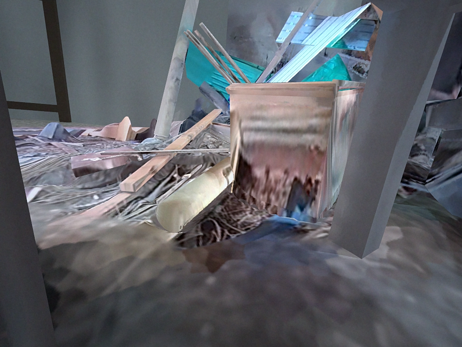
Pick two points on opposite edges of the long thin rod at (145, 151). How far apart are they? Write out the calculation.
Actual size ≈ 26.4 cm
Opposite edges: (100, 153), (228, 150)
Size in the image = √((228 − 100)² + (153 − 150)²) = 128 px
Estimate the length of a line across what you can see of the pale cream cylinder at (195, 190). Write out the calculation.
Actual size ≈ 4.6 cm
Opposite edges: (189, 182), (206, 206)
Size in the image = √((206 − 189)² + (206 − 182)²) = 29 px
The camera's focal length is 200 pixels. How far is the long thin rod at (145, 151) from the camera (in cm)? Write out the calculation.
Distance from the camera = focal length × actual size ÷ size in the image = 200 × 26.4 ÷ 128 = 41.2 cm
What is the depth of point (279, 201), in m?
0.331
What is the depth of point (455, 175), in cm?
30.5
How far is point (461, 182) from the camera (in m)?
0.295
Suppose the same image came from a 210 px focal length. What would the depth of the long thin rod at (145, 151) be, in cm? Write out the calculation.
Distance from the camera = focal length × actual size ÷ size in the image = 210 × 26.4 ÷ 128 = 43.3 cm
